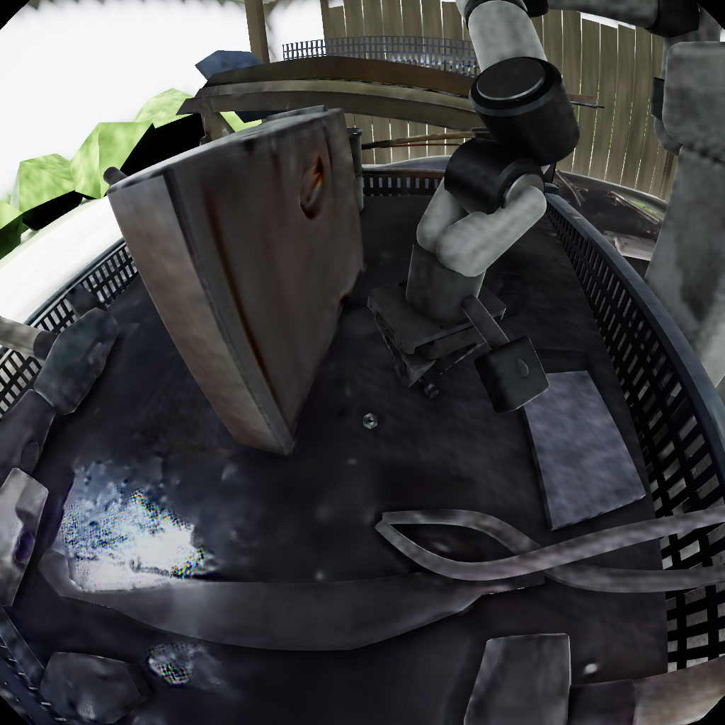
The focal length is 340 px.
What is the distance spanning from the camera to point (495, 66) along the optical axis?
14.7 cm

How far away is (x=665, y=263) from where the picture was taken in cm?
29.3

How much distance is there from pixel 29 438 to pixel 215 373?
0.311 meters

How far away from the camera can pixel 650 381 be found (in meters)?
0.264

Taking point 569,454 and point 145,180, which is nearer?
point 145,180

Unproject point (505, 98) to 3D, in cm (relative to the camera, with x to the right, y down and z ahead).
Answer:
(8.2, -15.2, 14.2)

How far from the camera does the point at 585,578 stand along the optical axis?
0.152 meters

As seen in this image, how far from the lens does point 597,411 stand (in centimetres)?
28.7

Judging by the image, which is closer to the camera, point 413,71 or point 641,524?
point 641,524

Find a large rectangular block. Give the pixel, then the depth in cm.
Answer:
(278, 287), 24.2 cm

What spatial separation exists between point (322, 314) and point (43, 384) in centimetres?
36.8

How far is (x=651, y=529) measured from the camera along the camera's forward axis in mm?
149

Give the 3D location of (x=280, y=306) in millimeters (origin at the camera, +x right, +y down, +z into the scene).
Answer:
(-62, -43, 251)

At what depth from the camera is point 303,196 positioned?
0.274m

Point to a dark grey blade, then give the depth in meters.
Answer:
(290,621), 0.184 meters

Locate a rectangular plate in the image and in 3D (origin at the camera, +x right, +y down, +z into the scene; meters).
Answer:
(571, 415), at (0.206, 0.052, 0.289)

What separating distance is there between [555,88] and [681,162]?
294 mm

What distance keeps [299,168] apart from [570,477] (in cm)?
34.0

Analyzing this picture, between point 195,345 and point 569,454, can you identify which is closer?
point 195,345

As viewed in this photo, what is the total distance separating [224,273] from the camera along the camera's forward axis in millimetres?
175
